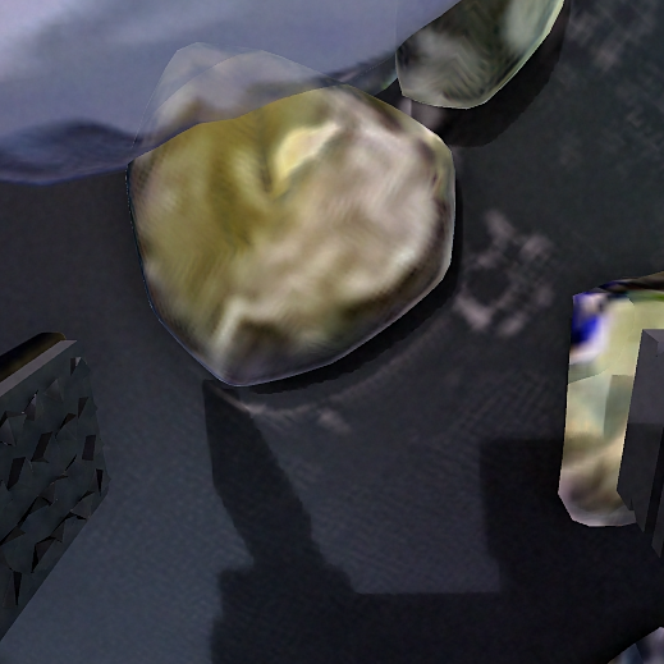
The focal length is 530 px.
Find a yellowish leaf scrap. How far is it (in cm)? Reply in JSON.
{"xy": [220, 206], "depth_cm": 8.0}
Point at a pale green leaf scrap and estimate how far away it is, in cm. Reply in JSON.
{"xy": [489, 26], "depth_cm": 7.2}
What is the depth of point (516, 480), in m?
0.108
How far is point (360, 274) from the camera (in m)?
0.084
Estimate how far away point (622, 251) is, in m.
0.094
